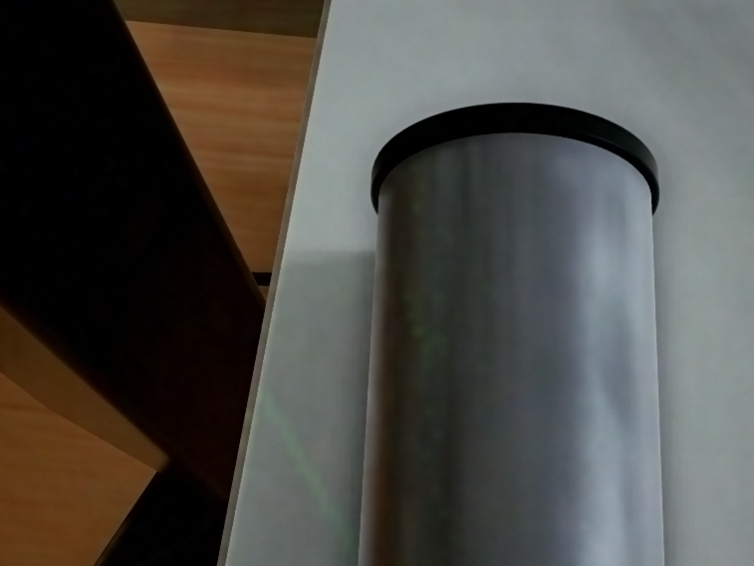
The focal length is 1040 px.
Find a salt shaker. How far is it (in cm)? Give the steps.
Position in the image: (525, 266)
Edges: (364, 448), (660, 448)
Size in pixels = 660 - 364 = 296 px
Actual size: about 3.0 cm
Depth = focal length * actual size / size in pixels = 1040 * 3.0 / 296 = 10.5 cm
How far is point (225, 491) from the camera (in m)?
0.683
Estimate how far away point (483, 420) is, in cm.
9.7
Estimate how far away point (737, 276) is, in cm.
13.7
